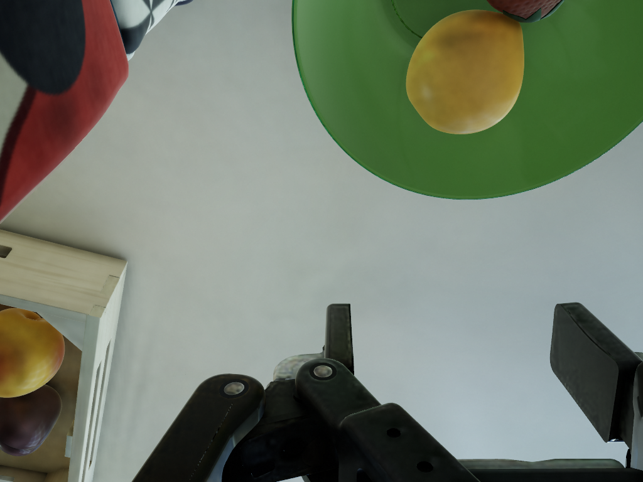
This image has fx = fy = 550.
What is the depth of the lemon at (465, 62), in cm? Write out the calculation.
Real span ≈ 5.6 cm
Edges: (465, 10), (465, 134)
Span in pixels = 134 - 10 = 124 px
Depth = focal length · real span / span in pixels = 550 · 5.6 / 124 = 24.8 cm
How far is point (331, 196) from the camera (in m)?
0.346
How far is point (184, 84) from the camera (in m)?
0.303
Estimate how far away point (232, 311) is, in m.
0.407
